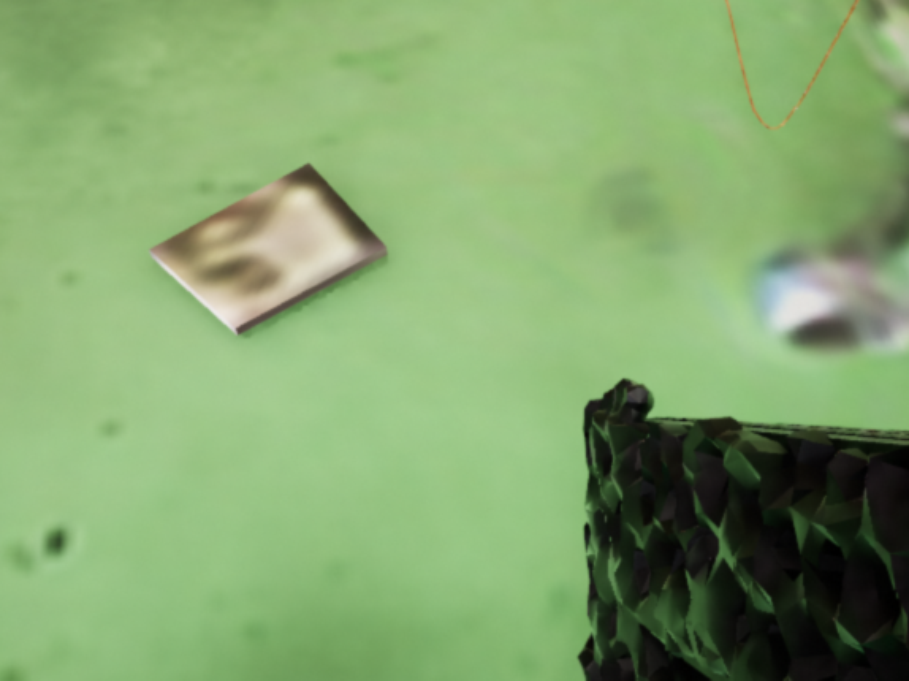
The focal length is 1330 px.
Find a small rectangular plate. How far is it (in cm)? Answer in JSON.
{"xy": [255, 252], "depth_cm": 15.8}
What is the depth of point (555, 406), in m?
0.148
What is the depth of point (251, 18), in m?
0.187
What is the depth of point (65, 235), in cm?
16.3
